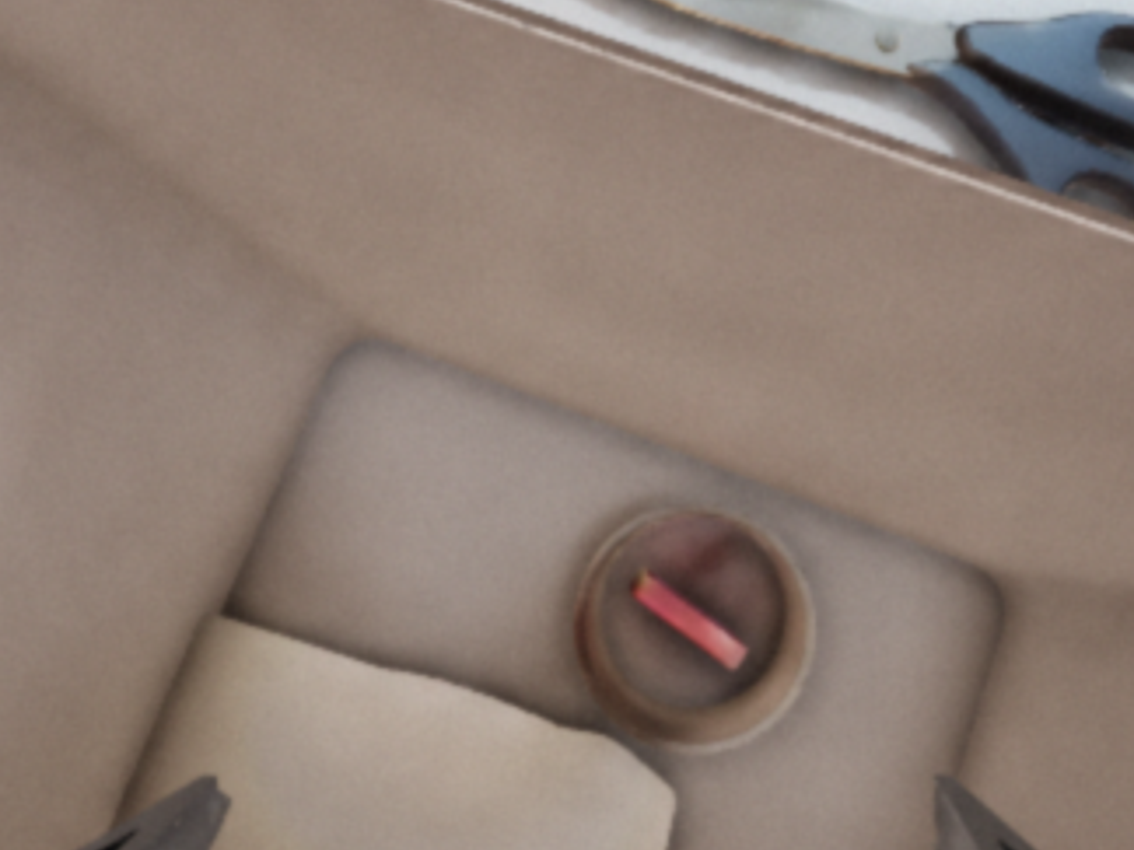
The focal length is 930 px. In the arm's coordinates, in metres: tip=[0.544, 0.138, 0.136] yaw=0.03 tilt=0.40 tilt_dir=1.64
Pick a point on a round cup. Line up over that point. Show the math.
Round cup: at (694, 718)
Where the gripper would land: (643, 614)
Gap right in the picture ≈ 0.014 m
Gap up in the picture ≈ -0.026 m
Picture right, in the arm's axes = (cos(yaw), sin(yaw)) = (cos(0.03), sin(0.03)) = (1.000, 0.030)
Picture up, in the arm's axes = (-sin(yaw), cos(yaw)) = (-0.030, 1.000)
Move = gap right × picture right + gap up × picture up = 0.014 × (1.000, 0.030) + (-0.026) × (-0.030, 1.000) = (0.015, -0.026) m
New position = tip + move = (0.544, 0.138) + (0.015, -0.026) = (0.559, 0.112) m
Distance to move = √(0.015² + (-0.026)²) = 0.030 m
Lined up already (within 0.02 m)? 0.030 ≥ 0.02, so no
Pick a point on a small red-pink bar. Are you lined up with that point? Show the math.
Small red-pink bar: at (729, 652)
Where the gripper would land: (643, 614)
Gap right in the picture ≈ 0.024 m
Gap up in the picture ≈ -0.009 m
Picture right, in the arm's axes = (cos(yaw), sin(yaw)) = (cos(0.03), sin(0.03)) = (1.000, 0.030)
Picture up, in the arm's axes = (-sin(yaw), cos(yaw)) = (-0.030, 1.000)
Move = gap right × picture right + gap up × picture up = 0.024 × (1.000, 0.030) + (-0.009) × (-0.030, 1.000) = (0.024, -0.008) m
New position = tip + move = (0.544, 0.138) + (0.024, -0.008) = (0.568, 0.130) m
Distance to move = √(0.024² + (-0.008)²) = 0.025 m
Lined up (within 0.02 m)? 0.025 ≥ 0.02, so no
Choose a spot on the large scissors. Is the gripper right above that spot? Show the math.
Large scissors: at (1034, 78)
Where the gripper would land: (643, 614)
Gap right in the picture ≈ 0.113 m
Gap up in the picture ≈ 0.153 m
Picture right, in the arm's axes = (cos(yaw), sin(yaw)) = (cos(0.03), sin(0.03)) = (1.000, 0.030)
Picture up, in the arm's axes = (-sin(yaw), cos(yaw)) = (-0.030, 1.000)
Move = gap right × picture right + gap up × picture up = 0.113 × (1.000, 0.030) + 0.153 × (-0.030, 1.000) = (0.108, 0.156) m
New position = tip + move = (0.544, 0.138) + (0.108, 0.156) = (0.652, 0.294) m
Distance to move = √(0.108² + 0.156²) = 0.190 m
Lined up (within 0.02 m)? 0.190 ≥ 0.02, so no
